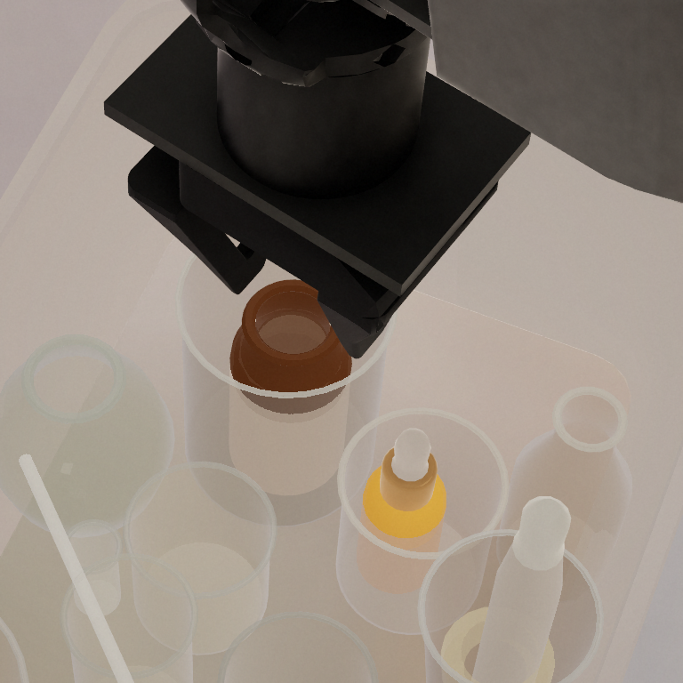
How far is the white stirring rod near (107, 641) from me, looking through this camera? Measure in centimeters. Roughly 66.8 centimeters.
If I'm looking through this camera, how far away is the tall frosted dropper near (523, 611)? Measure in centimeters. Looks like 65.6 centimeters.
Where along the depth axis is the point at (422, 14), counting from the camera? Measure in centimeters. Around 54.0 centimeters.
